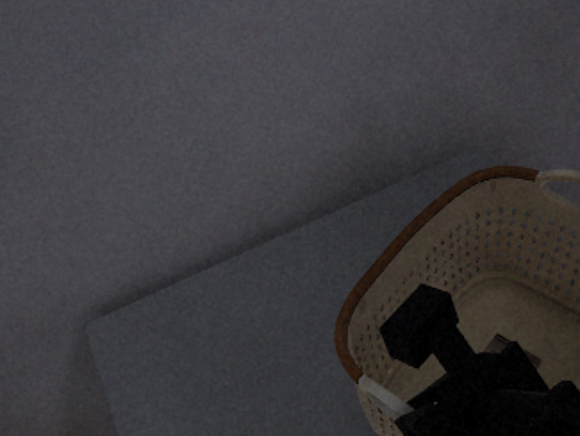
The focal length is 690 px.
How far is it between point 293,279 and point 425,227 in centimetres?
26.4

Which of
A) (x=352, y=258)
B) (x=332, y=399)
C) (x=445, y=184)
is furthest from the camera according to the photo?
(x=445, y=184)

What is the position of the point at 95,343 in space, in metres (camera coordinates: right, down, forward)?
(-0.235, 0.152, 0.843)

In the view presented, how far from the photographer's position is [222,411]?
0.747 meters

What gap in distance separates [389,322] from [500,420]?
0.272ft

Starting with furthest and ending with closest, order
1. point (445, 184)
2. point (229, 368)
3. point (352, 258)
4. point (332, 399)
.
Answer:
point (445, 184), point (352, 258), point (229, 368), point (332, 399)

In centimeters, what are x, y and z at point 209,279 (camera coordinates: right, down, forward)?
(-10.3, 7.9, 88.7)

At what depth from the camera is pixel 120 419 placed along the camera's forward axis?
0.762 m

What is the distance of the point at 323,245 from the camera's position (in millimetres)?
896

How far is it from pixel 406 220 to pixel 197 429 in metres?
0.376

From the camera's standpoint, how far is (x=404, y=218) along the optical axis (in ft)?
2.976

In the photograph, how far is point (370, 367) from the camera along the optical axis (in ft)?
2.146

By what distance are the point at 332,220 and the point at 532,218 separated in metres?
0.305

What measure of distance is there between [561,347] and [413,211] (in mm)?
291

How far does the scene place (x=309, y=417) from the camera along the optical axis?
72.4cm

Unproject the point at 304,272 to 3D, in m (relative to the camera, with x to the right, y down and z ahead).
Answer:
(0.018, 0.069, 0.869)

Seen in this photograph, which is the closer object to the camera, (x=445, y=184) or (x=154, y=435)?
(x=154, y=435)

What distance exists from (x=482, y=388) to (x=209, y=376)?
0.429 metres

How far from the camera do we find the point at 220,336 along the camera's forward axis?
81.9 centimetres

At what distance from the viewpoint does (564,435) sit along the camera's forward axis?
353 millimetres

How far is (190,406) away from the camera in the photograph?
2.489ft

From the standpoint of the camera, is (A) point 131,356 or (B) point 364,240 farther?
(B) point 364,240

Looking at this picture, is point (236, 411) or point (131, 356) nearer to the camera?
point (236, 411)
